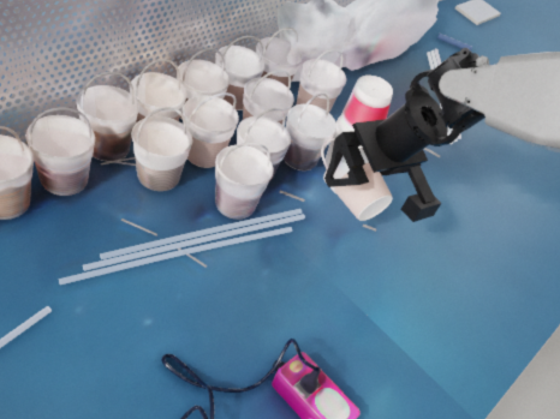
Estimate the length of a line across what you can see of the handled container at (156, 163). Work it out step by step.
Physical size ≈ 7.1 cm
Edges: (134, 153), (192, 145)
Apparent size = sqrt((192 - 134)^2 + (153 - 145)^2) = 59 px
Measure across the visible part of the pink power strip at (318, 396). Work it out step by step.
Physical size ≈ 5.2 cm
Edges: (299, 415), (333, 383)
Apparent size = sqrt((333 - 299)^2 + (415 - 383)^2) = 47 px
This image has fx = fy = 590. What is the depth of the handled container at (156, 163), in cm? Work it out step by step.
Distance from the camera = focal length * physical size / apparent size = 590 * 7.1 / 59 = 71.0 cm
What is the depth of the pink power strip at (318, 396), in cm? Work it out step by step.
Distance from the camera = focal length * physical size / apparent size = 590 * 5.2 / 47 = 65.3 cm
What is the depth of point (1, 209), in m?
0.674
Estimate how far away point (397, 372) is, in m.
0.732
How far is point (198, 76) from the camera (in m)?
0.880
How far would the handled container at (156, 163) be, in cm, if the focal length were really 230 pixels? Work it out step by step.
Distance from the camera = focal length * physical size / apparent size = 230 * 7.1 / 59 = 27.7 cm
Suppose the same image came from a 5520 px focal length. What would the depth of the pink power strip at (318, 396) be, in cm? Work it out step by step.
Distance from the camera = focal length * physical size / apparent size = 5520 * 5.2 / 47 = 610.7 cm
